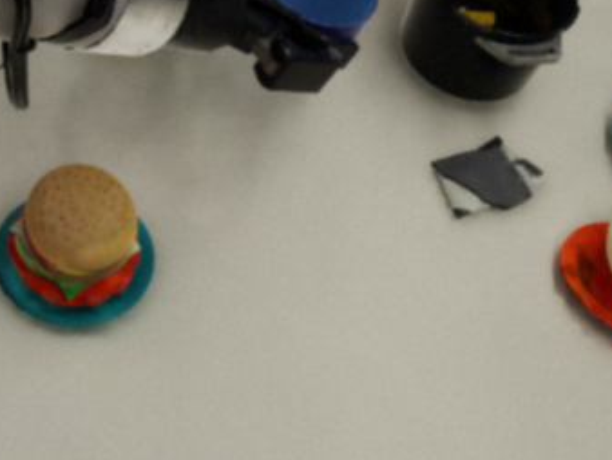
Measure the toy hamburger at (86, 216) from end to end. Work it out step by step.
Real size ≈ 6.5 cm
Opposite edges: (25, 216), (137, 216)
Size in pixels = 137 − 25 = 112 px
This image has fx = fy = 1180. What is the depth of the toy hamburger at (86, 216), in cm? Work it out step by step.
Depth = focal length × real size / size in pixels = 1180 × 6.5 / 112 = 68.5 cm
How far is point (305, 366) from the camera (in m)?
0.72
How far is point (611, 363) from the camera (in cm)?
76.7
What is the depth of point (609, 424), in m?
0.74
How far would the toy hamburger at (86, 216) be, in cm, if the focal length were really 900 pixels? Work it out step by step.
Depth = focal length × real size / size in pixels = 900 × 6.5 / 112 = 52.2 cm
